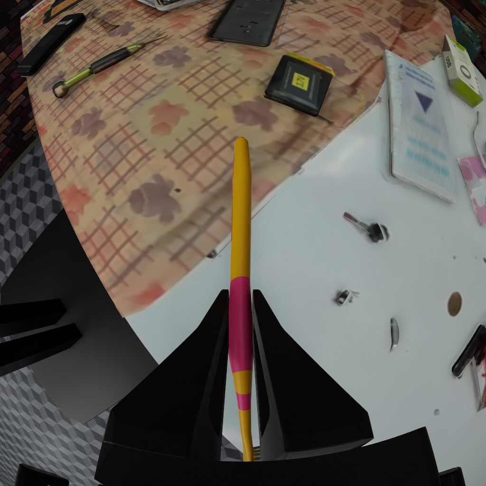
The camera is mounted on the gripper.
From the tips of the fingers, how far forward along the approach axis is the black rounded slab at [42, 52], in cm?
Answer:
20.3 cm
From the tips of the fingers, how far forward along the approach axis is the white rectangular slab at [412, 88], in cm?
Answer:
15.7 cm
